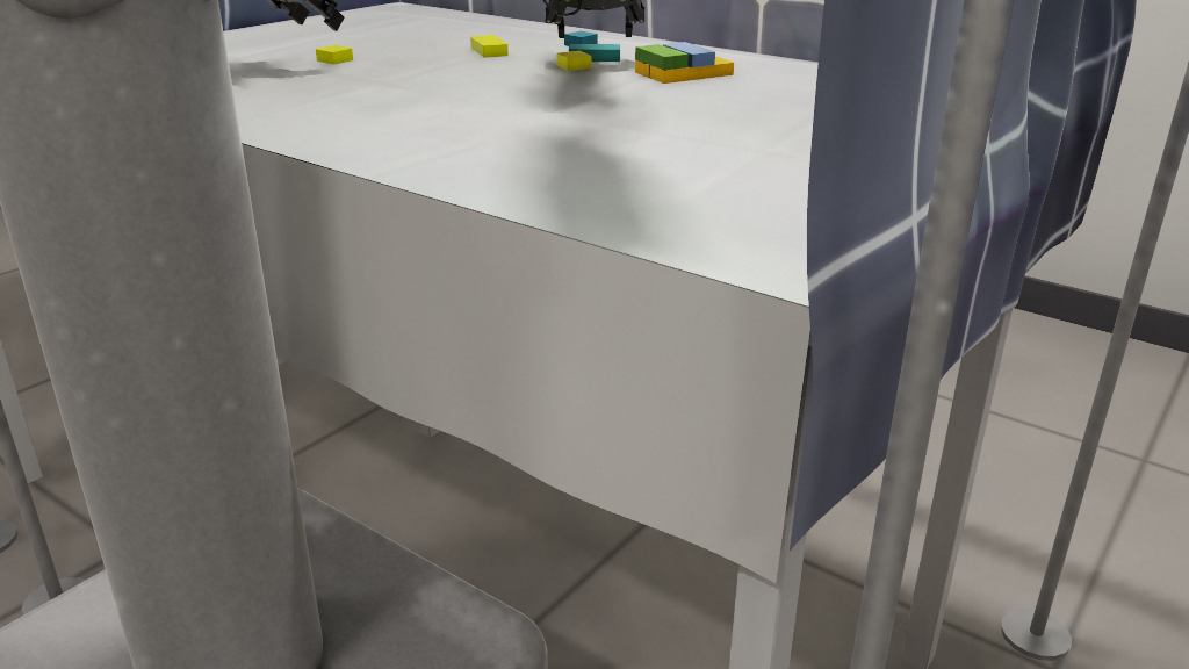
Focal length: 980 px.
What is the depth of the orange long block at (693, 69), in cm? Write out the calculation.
Actual size ≈ 9.4 cm
Endpoints: (650, 75), (733, 65)
Apparent size = √((733 − 650)² + (75 − 65)²) = 84 px
Depth = focal length × actual size / apparent size = 980 × 9.4 / 84 = 109.7 cm
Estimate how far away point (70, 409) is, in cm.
74.9
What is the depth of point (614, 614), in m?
1.38
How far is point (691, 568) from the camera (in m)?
1.46
